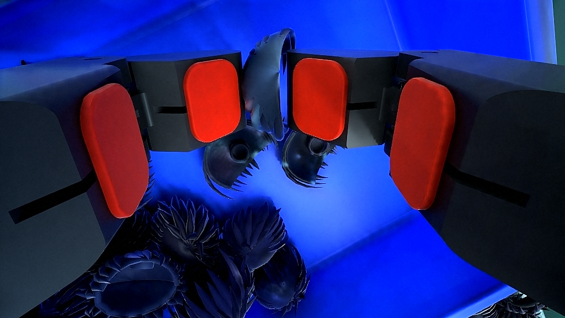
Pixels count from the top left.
Query: I wonder if point (294, 200) is further away from the camera than point (517, 27). (yes/no)
Result: Yes.
Query: I want to know how far the black back shell near (268, 97) is from the camera. Roughly is fine. Don't use digits.
Result: Thirteen centimetres.
Query: What is the depth value of point (225, 146)? Roughly is fine. Don't use digits.
Result: Twenty-one centimetres.
Query: Give the 3D distance separating the black back shell near (268, 97) and point (225, 146). Roughly is fine. Don't use digits.
Result: Nine centimetres.
Query: Is it point (357, 0) or point (4, 77) that's farther from the camera?
Result: Point (357, 0).
Query: need distance point (4, 77) to point (517, 27)
Roughly is fine. Don't use digits.
Result: Nineteen centimetres.
Query: depth from camera for point (33, 157)
Roughly is fine. Don't use digits.
Result: Five centimetres.
